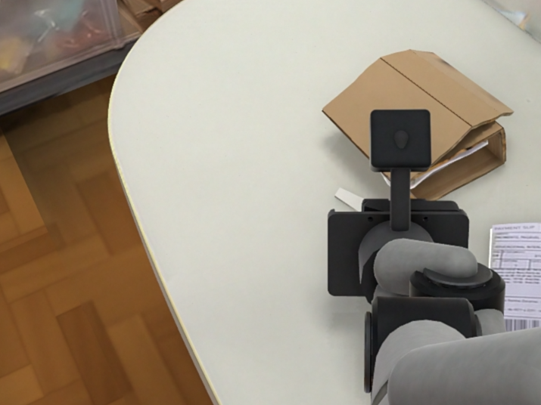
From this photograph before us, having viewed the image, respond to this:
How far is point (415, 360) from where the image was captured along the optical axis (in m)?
0.29

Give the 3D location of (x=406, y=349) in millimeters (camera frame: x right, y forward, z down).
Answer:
(60, 397, 65)

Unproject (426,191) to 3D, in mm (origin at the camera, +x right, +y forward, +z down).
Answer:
(135, 769, -10)

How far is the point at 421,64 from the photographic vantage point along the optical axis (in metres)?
0.78

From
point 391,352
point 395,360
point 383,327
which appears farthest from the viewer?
point 383,327

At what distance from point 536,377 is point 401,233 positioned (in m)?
0.40

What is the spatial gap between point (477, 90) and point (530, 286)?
0.614 ft

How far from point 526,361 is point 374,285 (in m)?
0.39

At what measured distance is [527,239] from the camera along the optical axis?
0.72m

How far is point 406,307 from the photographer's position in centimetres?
49.6

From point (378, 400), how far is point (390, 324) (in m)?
0.14

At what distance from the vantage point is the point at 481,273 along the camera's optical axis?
0.55 meters

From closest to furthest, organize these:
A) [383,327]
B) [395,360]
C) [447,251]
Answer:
1. [395,360]
2. [383,327]
3. [447,251]

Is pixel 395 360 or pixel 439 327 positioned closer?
pixel 395 360

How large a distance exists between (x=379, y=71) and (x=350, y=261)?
20.0 cm

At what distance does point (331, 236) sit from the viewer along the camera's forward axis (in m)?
0.65

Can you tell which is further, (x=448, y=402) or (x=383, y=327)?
(x=383, y=327)

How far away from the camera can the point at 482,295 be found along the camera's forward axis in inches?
20.81

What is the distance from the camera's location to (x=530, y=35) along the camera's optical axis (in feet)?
2.90

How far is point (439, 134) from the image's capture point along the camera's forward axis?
731mm

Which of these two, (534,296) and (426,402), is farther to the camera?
(534,296)

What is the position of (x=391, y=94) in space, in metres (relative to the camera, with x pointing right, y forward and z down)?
(0.104, 0.763, -0.093)

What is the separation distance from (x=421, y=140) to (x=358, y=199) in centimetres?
16.1
